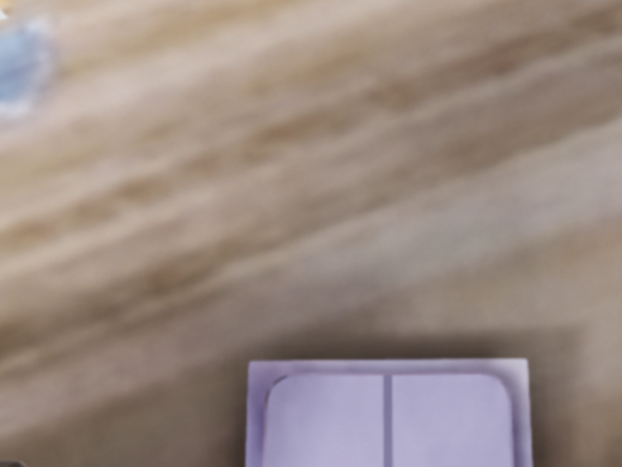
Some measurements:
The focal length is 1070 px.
Which one is closer to the lens, the point at 591,170 or the purple toy building block located at 364,457, in this image?
the purple toy building block located at 364,457
distance the point at 388,452 and the point at 594,360
(Unit: centimetres)
3.9 cm
In this image, which is closer: the point at 388,452 or the point at 255,43?
the point at 388,452
Looking at this photo, what's the depth of the point at 594,360? (Unit: centimetres)
13.7 cm
